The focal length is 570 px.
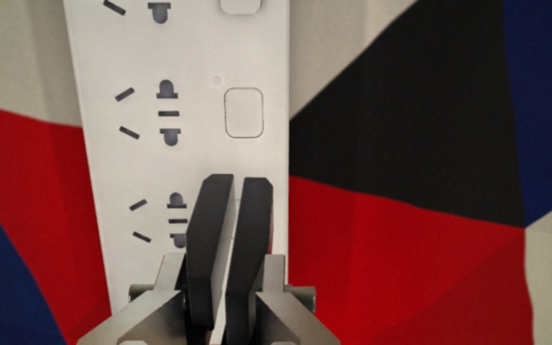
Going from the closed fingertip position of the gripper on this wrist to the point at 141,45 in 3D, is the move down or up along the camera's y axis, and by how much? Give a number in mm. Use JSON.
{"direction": "up", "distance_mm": 48}

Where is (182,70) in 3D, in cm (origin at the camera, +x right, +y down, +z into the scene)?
(-3.1, -3.4, 18.8)

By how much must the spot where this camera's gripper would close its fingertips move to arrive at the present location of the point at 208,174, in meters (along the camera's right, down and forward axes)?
(-0.012, -0.007, 0.023)

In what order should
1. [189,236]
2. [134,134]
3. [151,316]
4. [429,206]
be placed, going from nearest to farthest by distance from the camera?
[151,316] < [189,236] < [134,134] < [429,206]

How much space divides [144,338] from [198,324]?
2.0 centimetres

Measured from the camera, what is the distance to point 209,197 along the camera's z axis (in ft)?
0.54

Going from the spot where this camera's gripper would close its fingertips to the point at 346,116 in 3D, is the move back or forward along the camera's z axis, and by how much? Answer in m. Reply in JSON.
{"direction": "forward", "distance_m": 0.044}

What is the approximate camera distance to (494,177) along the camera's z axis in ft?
0.77

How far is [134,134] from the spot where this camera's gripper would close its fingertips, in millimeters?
47

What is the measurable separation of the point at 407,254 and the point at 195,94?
0.393 feet

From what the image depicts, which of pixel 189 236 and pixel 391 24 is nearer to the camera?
pixel 189 236

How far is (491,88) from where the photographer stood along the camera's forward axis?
218 mm

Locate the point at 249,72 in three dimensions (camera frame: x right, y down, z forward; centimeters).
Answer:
(-0.9, -3.3, 18.8)

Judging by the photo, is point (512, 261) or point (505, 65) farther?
point (512, 261)

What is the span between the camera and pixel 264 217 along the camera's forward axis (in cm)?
15.5

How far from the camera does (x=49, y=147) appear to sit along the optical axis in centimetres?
23.0

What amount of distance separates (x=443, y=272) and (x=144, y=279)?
13.0 centimetres

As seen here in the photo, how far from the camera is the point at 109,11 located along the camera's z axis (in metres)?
0.18

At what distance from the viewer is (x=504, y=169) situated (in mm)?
232

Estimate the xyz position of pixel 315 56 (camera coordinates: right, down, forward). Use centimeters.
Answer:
(1.5, -4.4, 21.5)

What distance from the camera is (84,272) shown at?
10.08 inches

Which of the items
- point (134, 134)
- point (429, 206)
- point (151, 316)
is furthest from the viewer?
point (429, 206)

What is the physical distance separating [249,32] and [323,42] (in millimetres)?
40

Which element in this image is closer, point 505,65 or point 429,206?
point 505,65

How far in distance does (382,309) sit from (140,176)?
0.426 feet

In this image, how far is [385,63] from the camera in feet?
0.71

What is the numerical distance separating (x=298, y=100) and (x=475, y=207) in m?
0.09
